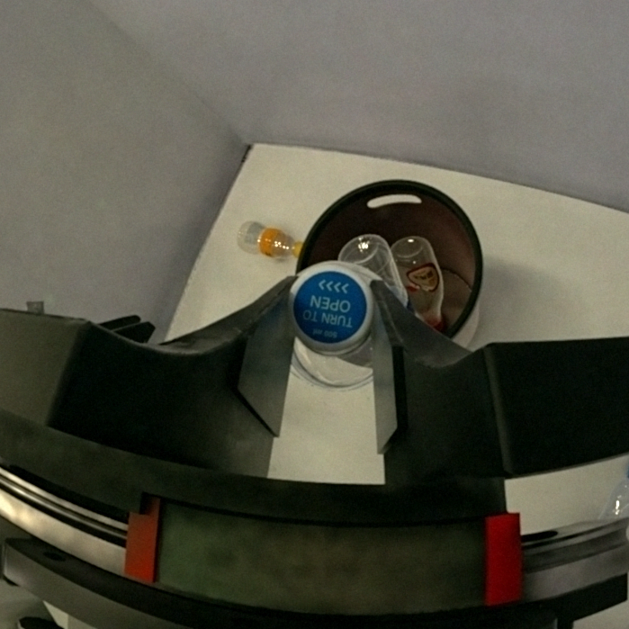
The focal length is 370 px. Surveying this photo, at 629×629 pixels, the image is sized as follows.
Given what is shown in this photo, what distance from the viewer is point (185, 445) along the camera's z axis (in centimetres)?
5.8

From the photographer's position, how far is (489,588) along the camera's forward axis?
0.068ft

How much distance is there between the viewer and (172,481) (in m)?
0.03

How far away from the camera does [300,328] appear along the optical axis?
0.12 meters

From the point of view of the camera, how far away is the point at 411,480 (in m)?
0.07

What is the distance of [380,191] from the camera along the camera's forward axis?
1.256 feet

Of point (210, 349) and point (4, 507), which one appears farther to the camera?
point (210, 349)

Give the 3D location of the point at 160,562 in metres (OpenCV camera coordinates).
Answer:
(-0.013, 0.021, 0.024)

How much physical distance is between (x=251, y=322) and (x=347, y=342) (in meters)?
0.04

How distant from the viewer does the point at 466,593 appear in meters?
0.02

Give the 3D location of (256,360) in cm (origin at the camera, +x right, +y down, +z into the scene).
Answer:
(-1.4, 1.2, 9.2)

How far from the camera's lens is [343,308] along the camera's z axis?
0.12m

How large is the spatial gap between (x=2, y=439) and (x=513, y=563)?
47 millimetres

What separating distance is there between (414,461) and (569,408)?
0.136 ft

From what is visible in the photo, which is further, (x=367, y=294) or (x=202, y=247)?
(x=202, y=247)

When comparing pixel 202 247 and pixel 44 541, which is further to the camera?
pixel 202 247

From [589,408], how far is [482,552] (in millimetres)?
16
